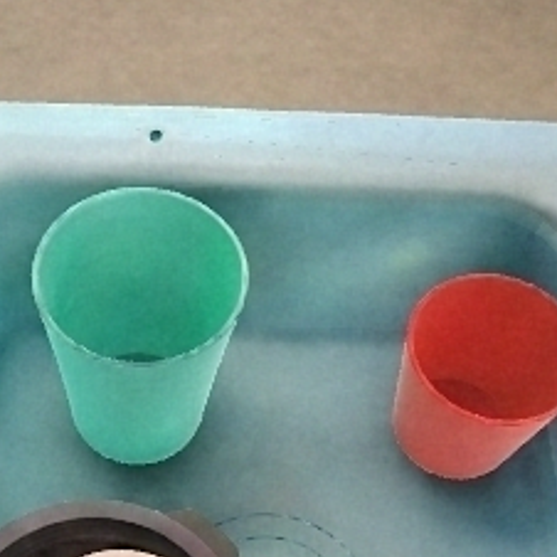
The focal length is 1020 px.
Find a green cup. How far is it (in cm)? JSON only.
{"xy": [181, 272], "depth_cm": 26.7}
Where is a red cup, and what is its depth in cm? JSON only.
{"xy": [459, 365], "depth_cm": 29.3}
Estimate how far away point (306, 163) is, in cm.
27.2
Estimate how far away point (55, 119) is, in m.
0.278
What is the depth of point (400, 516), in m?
0.282
